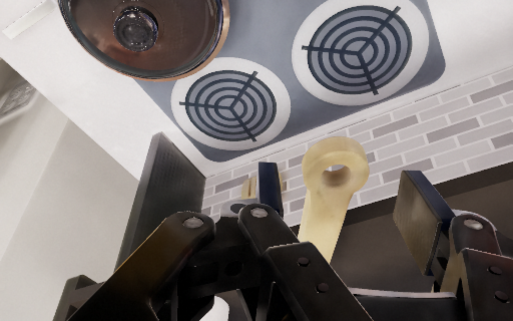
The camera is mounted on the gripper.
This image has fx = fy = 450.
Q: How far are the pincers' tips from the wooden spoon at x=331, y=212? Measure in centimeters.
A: Something like 3.0 cm.
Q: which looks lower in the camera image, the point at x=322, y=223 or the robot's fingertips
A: The point at x=322, y=223 is lower in the camera image.
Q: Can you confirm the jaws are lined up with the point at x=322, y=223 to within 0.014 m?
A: no
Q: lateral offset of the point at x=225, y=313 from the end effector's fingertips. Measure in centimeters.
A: Just about 4.8 cm to the left.
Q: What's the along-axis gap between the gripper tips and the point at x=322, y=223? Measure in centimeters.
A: 2.2 cm more.
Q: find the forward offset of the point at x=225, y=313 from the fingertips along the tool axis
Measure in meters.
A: Estimated 0.068 m.
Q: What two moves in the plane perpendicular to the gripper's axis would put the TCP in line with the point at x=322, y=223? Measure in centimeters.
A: It's 0.1 cm to the right and 3.0 cm down in the gripper's frame.
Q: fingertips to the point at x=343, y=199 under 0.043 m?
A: yes
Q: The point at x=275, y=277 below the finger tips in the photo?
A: Yes.
